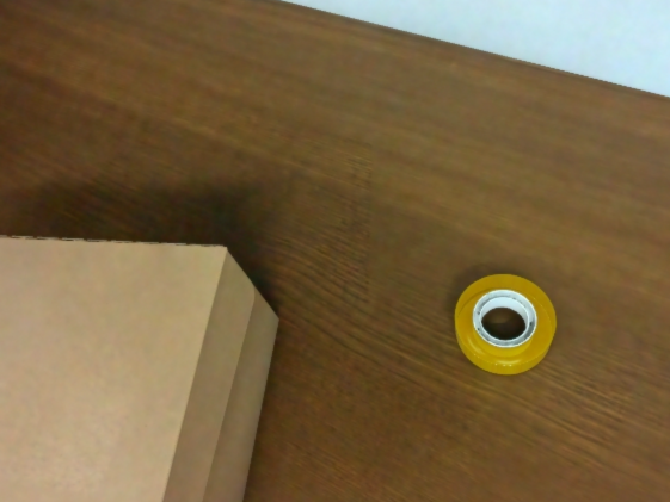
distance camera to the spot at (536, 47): 422 mm
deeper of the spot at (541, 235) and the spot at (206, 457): The spot at (541, 235)
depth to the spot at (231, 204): 433 mm
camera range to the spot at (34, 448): 267 mm
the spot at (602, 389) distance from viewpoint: 325 mm
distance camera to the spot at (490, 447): 324 mm
